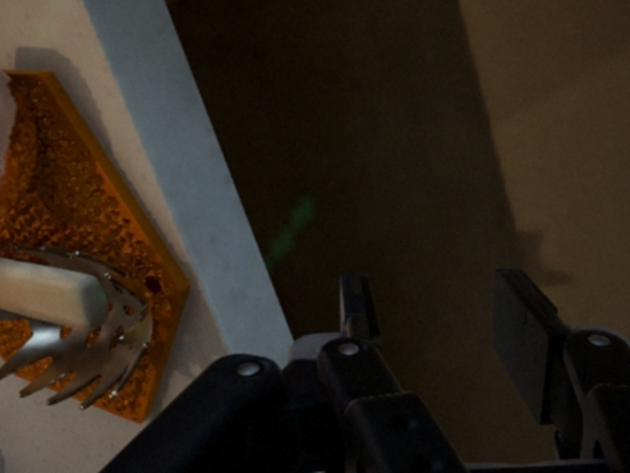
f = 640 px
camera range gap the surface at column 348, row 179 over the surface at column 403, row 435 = 33.9 cm.
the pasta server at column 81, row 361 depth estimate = 27.4 cm.
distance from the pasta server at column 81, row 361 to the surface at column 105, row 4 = 14.4 cm.
